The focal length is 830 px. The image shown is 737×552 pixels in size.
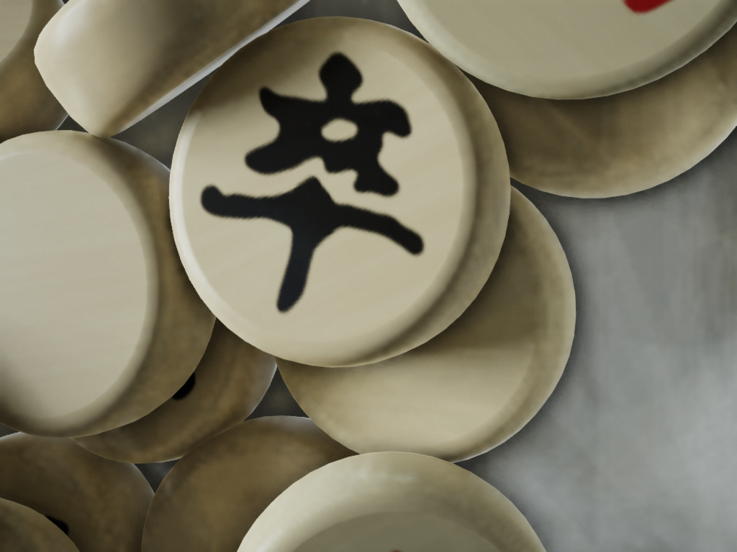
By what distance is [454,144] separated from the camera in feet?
0.328

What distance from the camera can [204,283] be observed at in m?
0.111

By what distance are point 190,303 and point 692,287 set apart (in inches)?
2.84

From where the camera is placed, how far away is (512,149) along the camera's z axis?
11.3cm

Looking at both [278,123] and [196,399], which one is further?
[196,399]

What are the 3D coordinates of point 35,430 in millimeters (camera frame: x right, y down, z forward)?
(-49, 23, 122)

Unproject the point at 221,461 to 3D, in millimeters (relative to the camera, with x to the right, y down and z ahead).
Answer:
(-23, 29, 129)

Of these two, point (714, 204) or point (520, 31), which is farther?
point (714, 204)

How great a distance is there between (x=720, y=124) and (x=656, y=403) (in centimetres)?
4.2

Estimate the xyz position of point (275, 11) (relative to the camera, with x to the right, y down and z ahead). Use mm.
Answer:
(-12, -33, 105)

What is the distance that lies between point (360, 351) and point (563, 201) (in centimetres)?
4.3

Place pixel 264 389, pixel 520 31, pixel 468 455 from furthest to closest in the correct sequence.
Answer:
pixel 264 389, pixel 468 455, pixel 520 31

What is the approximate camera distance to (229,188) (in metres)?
0.110

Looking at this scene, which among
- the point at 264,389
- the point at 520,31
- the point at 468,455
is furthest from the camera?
the point at 264,389

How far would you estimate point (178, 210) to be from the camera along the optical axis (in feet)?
0.368

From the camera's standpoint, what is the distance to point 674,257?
0.122 meters

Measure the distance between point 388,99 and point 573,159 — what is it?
0.088ft

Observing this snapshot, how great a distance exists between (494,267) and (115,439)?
68mm

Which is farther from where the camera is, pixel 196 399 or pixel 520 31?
pixel 196 399

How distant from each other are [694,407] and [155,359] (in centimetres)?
7.8

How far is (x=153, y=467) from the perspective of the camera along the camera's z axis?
0.152 metres

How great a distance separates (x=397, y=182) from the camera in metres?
0.102

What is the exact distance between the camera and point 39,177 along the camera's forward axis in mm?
120
